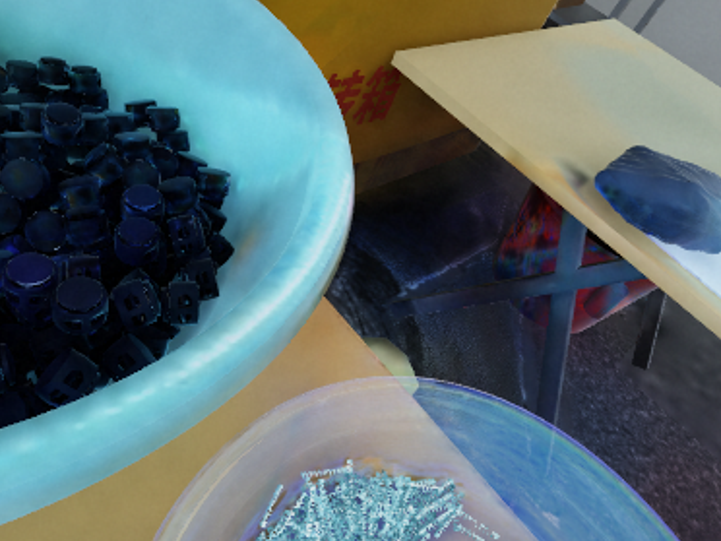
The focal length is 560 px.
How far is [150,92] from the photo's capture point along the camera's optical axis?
0.983 feet

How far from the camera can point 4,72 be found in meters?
0.284

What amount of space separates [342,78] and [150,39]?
1.126ft

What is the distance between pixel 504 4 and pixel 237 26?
57.5 cm

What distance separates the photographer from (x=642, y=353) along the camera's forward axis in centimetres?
120.5

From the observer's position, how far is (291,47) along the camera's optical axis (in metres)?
0.248

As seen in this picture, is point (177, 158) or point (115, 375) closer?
point (115, 375)

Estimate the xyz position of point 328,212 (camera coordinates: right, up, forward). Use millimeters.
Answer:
(-11, 19, 184)

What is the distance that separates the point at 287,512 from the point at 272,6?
0.408 metres

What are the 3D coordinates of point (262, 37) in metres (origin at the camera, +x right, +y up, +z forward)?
(-0.046, 0.108, 0.256)

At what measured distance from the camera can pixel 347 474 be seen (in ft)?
0.728

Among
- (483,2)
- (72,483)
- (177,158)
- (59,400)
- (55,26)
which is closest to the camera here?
(72,483)

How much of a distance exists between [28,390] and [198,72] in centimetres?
18.7

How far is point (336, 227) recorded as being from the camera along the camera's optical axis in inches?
7.17

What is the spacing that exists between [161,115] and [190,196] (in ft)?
0.218

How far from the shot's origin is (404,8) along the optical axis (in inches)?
23.36

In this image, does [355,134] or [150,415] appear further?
[355,134]

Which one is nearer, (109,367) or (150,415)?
(150,415)

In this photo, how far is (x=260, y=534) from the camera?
19.8 centimetres

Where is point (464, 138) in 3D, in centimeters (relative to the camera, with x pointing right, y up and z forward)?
(22.4, 28.8, 123.8)

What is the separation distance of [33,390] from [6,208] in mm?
91

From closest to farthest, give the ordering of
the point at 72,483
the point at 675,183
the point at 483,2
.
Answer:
the point at 72,483 → the point at 675,183 → the point at 483,2

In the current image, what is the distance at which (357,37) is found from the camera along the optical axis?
575 millimetres
